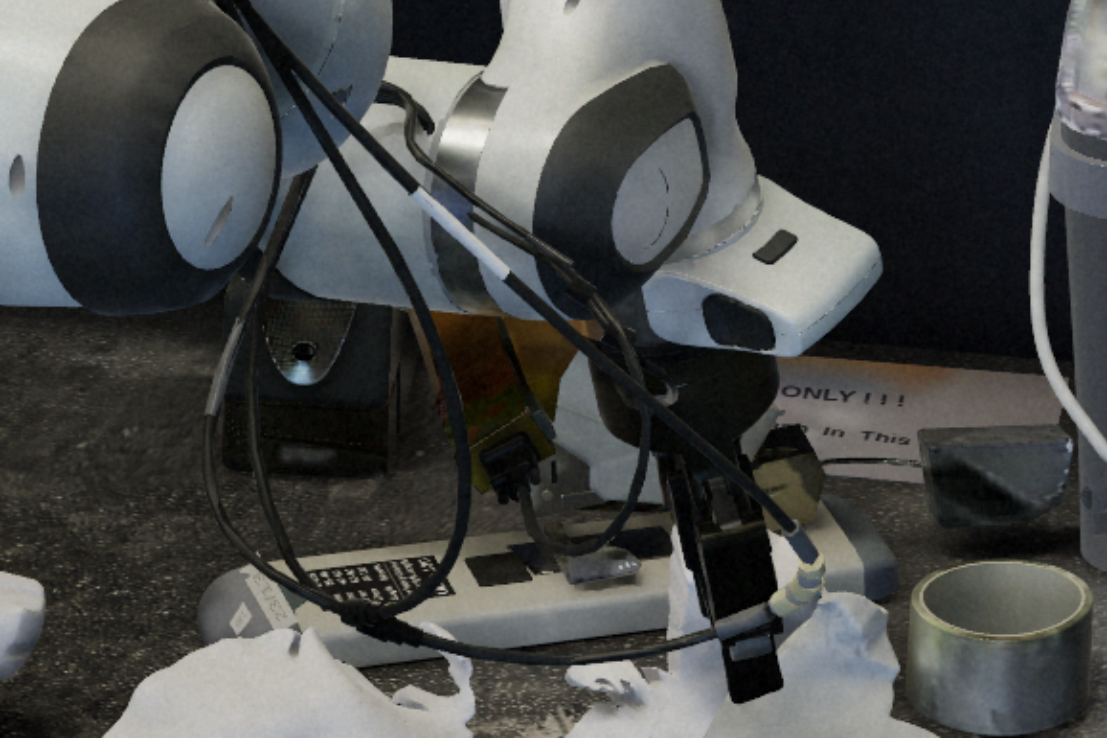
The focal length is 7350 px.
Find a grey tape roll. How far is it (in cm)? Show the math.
Position in the image: (971, 652)
Endpoints: (908, 643), (1091, 651)
Span in the image = √((1091 − 908)² + (651 − 643)²) = 183 px
True span ≈ 8.3 cm
Distance from the camera = focal length × true span / span in the image = 7350 × 8.3 / 183 = 333.4 cm
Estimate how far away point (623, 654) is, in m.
2.71
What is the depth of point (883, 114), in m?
3.62
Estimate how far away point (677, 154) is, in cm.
281.8
